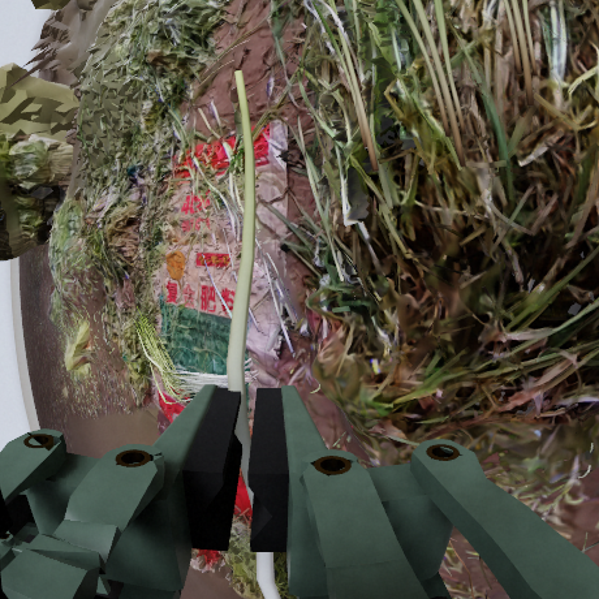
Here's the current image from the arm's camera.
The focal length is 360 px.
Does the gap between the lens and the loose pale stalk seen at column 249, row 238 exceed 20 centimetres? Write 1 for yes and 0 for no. 0
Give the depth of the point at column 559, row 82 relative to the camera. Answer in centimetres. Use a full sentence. Relative to the camera, the point at column 559, row 82 sits at a depth of 19.0 centimetres.
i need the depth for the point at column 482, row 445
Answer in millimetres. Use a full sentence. The depth of the point at column 482, row 445 is 375 millimetres.
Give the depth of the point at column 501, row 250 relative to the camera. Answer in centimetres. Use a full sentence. The distance between the lens and the point at column 501, row 250 is 28.1 centimetres.
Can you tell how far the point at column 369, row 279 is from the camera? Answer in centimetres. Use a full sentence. The distance between the lens and the point at column 369, row 279 is 39.6 centimetres.
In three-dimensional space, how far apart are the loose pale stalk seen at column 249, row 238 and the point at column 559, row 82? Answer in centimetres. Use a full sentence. The distance from the loose pale stalk seen at column 249, row 238 to the point at column 559, row 82 is 28.1 centimetres.
